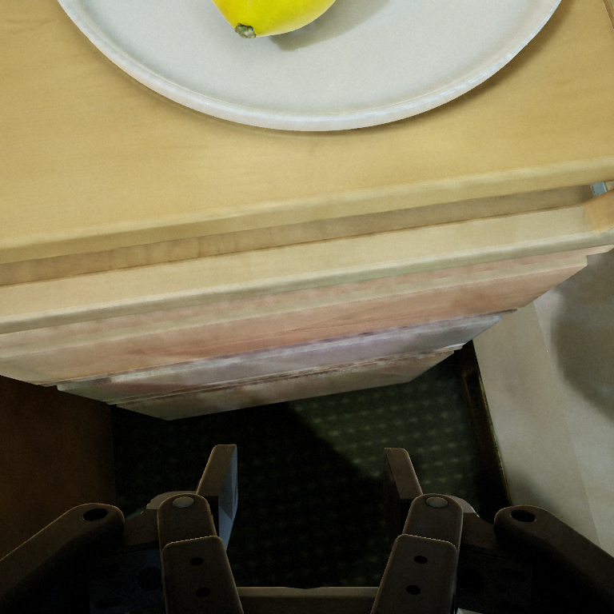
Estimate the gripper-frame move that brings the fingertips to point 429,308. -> Right 9 centimeters, up 2 centimeters and forward 22 centimeters
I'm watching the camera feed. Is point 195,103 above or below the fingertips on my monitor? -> Above
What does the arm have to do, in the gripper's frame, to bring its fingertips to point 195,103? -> Left 5 centimeters, up 13 centimeters and forward 8 centimeters
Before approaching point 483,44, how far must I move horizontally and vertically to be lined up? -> Right 8 centimeters and up 16 centimeters
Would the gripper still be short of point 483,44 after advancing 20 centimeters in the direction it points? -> No
